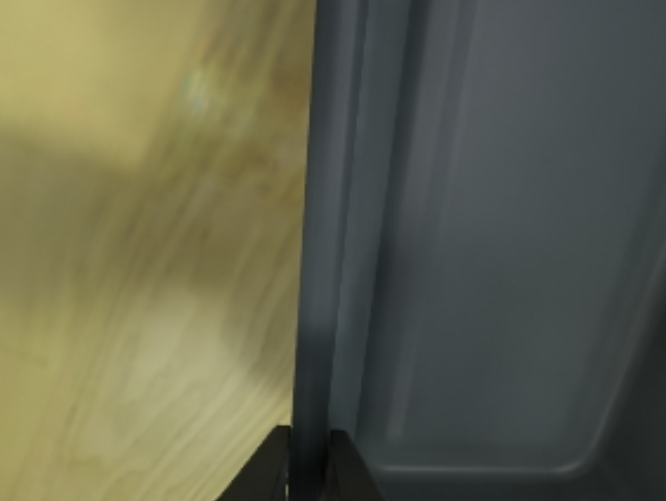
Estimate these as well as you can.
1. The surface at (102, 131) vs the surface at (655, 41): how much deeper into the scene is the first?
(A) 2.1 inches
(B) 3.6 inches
B
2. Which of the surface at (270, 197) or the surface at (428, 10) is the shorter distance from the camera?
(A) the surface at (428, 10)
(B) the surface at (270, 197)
A
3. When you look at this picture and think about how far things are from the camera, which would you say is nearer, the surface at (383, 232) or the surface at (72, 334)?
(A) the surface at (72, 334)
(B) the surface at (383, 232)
B
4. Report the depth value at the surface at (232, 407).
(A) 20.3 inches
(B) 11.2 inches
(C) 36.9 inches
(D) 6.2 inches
B
